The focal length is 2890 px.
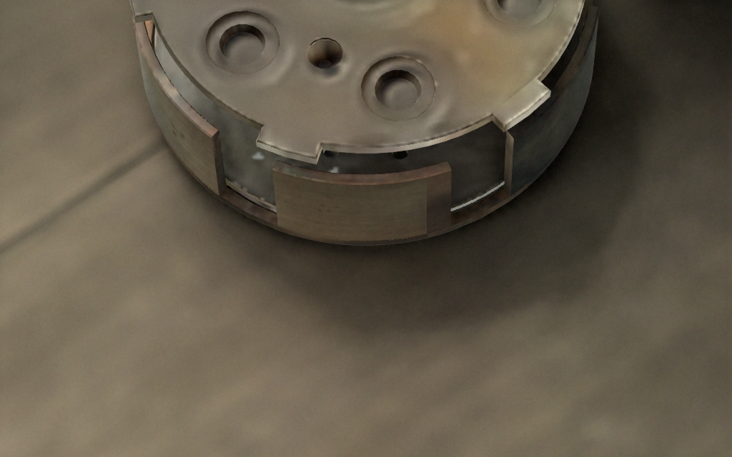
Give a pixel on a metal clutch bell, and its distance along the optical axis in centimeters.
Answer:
[367, 216], 69.2 centimeters

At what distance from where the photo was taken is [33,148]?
0.72 meters

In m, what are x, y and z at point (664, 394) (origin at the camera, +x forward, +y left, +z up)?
(0.688, -0.071, -0.040)

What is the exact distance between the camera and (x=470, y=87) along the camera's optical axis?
0.68 m

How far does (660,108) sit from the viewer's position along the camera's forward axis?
0.72 m

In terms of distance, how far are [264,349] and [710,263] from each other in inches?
4.35

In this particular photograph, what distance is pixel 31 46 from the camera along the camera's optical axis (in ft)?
2.42

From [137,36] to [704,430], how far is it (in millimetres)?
166

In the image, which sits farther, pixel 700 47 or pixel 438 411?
pixel 700 47

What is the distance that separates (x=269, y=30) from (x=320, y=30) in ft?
0.04

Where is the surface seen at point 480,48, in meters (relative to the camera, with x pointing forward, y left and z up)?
(0.681, -0.027, 0.043)

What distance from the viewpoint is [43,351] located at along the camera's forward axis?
696 millimetres

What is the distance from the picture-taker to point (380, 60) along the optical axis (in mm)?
680

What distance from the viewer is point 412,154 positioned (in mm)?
709

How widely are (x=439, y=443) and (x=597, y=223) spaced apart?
0.231 feet

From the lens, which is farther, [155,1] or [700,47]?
[700,47]

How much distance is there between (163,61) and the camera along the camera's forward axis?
0.72 m
